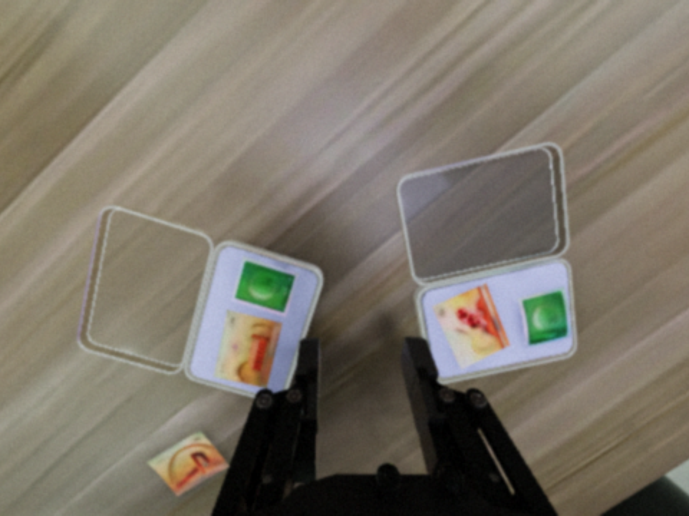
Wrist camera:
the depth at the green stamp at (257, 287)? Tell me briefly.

The depth at the green stamp at (257, 287) is 15.7 centimeters.

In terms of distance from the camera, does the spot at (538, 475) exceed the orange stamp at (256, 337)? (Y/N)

Y

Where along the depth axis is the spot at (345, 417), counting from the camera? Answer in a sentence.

From the lens, the spot at (345, 417) is about 18.4 centimeters away.

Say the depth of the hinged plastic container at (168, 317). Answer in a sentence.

The range from the camera to the hinged plastic container at (168, 317) is 16.4 centimeters.

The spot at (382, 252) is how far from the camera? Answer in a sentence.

The distance from the camera to the spot at (382, 252) is 16.6 centimeters.

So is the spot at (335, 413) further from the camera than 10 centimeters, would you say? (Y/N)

Y

